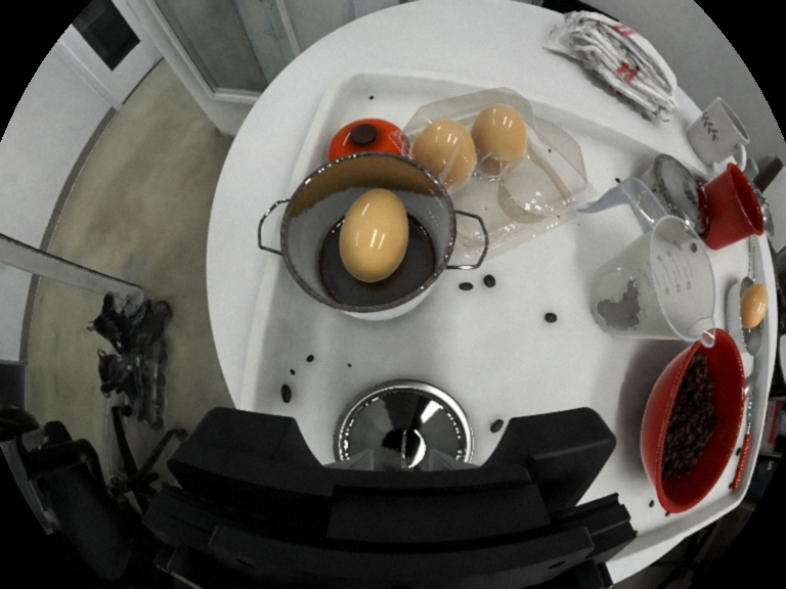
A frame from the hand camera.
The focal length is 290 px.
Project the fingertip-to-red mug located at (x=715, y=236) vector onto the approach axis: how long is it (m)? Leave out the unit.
0.097
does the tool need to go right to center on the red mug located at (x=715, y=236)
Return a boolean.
True
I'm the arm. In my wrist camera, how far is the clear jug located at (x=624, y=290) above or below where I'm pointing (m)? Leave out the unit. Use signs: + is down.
-0.084
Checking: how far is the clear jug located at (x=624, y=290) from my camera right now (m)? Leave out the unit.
0.146
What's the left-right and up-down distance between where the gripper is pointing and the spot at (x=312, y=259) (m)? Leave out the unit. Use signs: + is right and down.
[-0.064, -0.088]
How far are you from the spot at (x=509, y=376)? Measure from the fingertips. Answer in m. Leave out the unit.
0.098
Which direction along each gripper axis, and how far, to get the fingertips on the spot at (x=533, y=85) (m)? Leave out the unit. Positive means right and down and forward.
[0.157, -0.281, 0.221]
